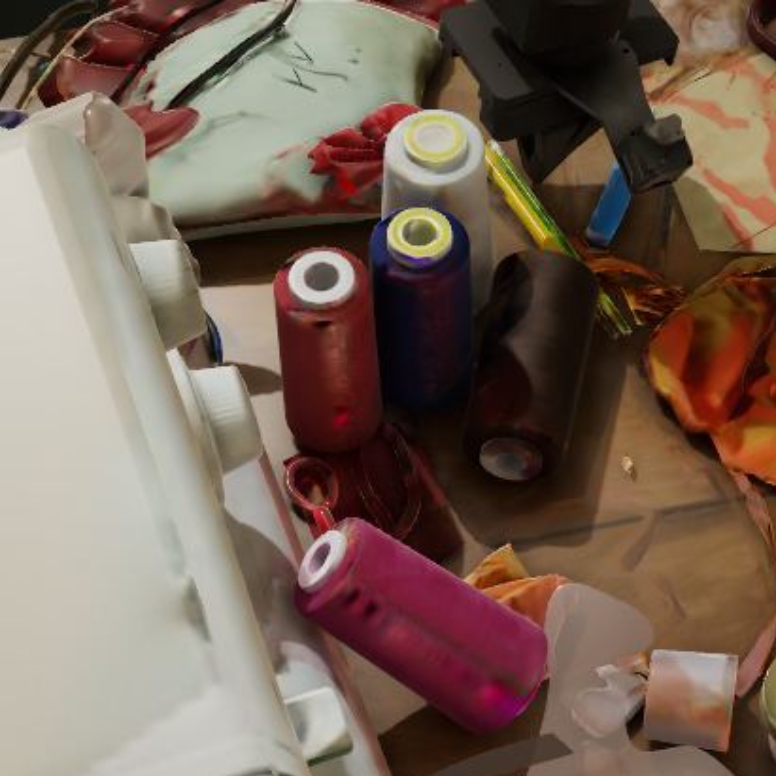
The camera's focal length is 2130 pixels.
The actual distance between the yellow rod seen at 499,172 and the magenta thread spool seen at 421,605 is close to 12.3 in.
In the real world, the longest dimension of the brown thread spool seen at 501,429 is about 4.5 in.
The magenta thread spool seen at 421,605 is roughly 2.1 in across.
